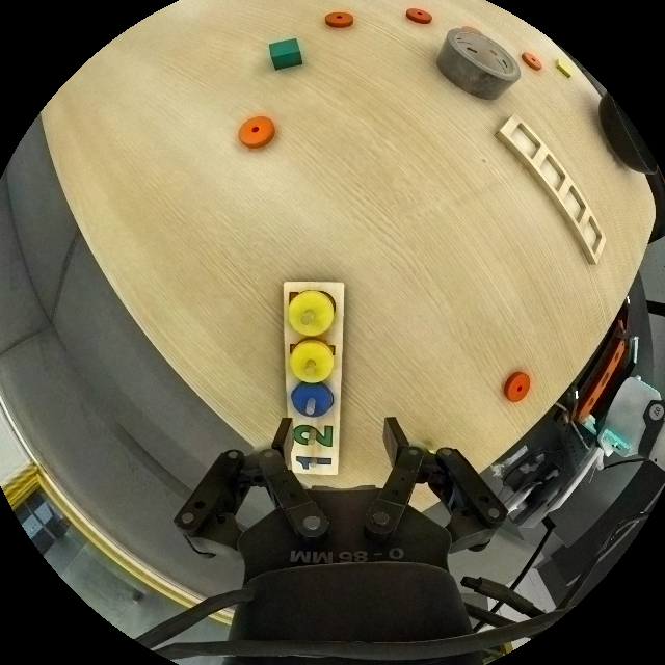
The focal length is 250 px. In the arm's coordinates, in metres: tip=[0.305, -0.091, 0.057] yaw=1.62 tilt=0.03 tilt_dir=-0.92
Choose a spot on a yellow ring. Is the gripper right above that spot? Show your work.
Yellow ring: pixel (301, 356)
Where the gripper would land: (338, 387)
Offset right in the image ≈ -0.031 m
Offset up in the image ≈ 0.039 m
Image right, in the arm's axes = (cos(yaw), sin(yaw)) = (cos(1.62), sin(1.62)) = (-0.049, 0.999)
Image up, in the arm's axes = (-sin(yaw), cos(yaw)) = (-0.999, -0.049)
Move = offset right × image right + offset up × image up = -0.031 × (-0.049, 0.999) + 0.039 × (-0.999, -0.049) = (-0.037, -0.033) m
Goal = tip + move = (0.305, -0.091) + (-0.037, -0.033) = (0.268, -0.124) m
Length of the move = √((-0.037)² + (-0.033)²) = 0.050 m
Lined up (within 0.02 m)? 0.050 ≥ 0.02, so no
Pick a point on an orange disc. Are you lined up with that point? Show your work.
Orange disc: pixel (260, 131)
Where the gripper would land: (338, 387)
Offset right in the image ≈ -0.077 m
Offset up in the image ≈ 0.255 m
Image right, in the arm's axes = (cos(yaw), sin(yaw)) = (cos(1.62), sin(1.62)) = (-0.049, 0.999)
Image up, in the arm's axes = (-sin(yaw), cos(yaw)) = (-0.999, -0.049)
Move = offset right × image right + offset up × image up = -0.077 × (-0.049, 0.999) + 0.255 × (-0.999, -0.049) = (-0.251, -0.089) m
Goal = tip + move = (0.305, -0.091) + (-0.251, -0.089) = (0.054, -0.180) m
Length of the move = √((-0.251)² + (-0.089)²) = 0.266 m
Lined up (within 0.02 m)? 0.266 ≥ 0.02, so no
